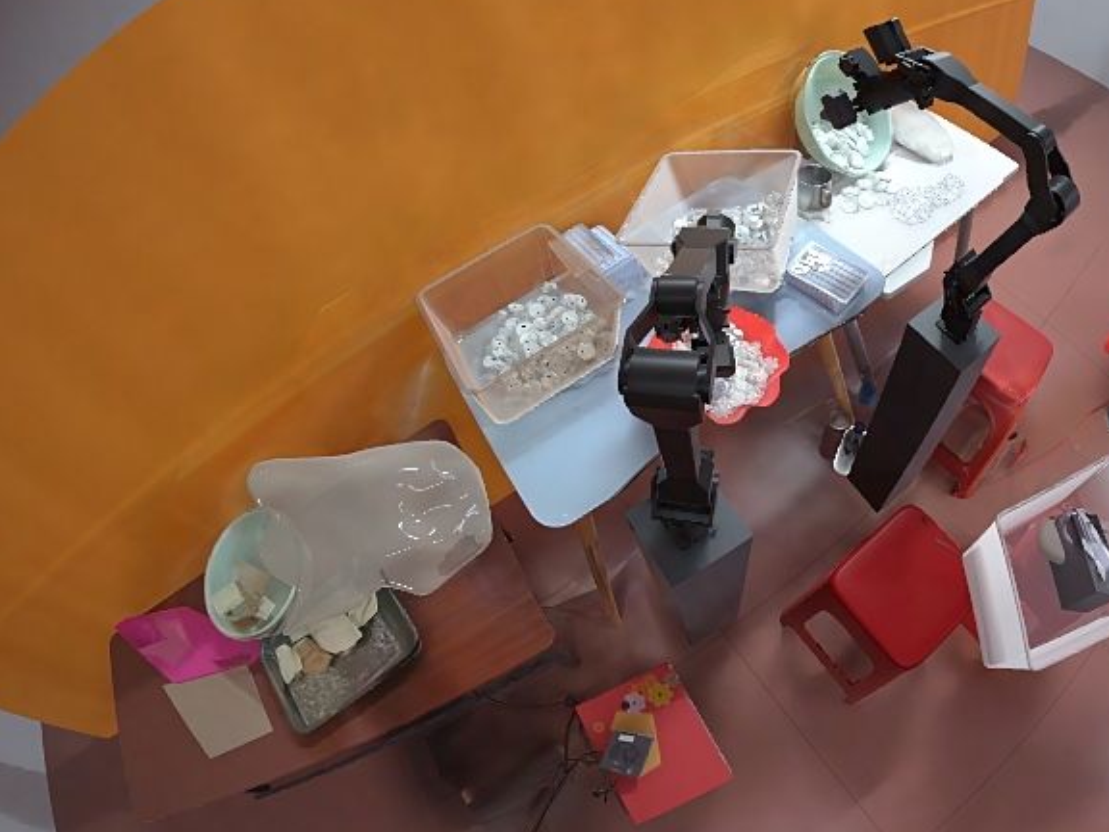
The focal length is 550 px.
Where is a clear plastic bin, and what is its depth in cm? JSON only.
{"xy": [513, 307], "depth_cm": 109.3}
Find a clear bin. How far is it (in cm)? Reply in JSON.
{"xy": [1027, 588], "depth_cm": 77.2}
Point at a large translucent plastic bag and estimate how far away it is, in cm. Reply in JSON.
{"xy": [314, 540], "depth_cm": 95.7}
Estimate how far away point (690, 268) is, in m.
0.54
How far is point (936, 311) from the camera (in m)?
0.89
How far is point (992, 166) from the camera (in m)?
1.15
